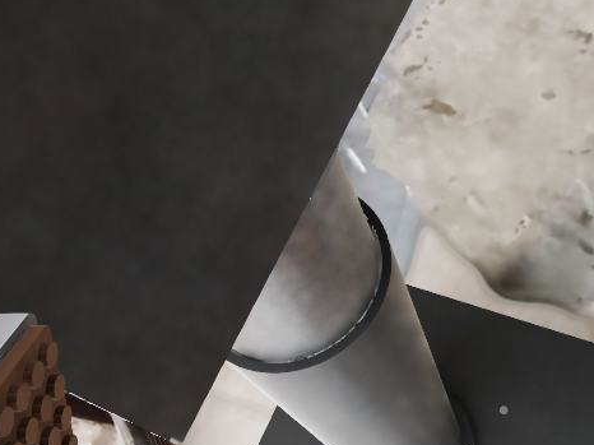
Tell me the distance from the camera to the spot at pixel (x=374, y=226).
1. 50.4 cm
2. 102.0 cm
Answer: 1.
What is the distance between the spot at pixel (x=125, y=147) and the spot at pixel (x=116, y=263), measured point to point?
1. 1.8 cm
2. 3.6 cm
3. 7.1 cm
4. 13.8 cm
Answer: 2.
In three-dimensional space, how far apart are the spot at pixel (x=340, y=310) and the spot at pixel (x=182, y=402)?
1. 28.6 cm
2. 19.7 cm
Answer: 2.
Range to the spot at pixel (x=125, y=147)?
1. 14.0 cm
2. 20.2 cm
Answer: 2.
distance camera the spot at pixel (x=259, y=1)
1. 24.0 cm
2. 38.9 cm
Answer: 1.
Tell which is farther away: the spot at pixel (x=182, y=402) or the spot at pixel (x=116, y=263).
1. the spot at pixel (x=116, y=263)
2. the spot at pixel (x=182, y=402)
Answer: 2.
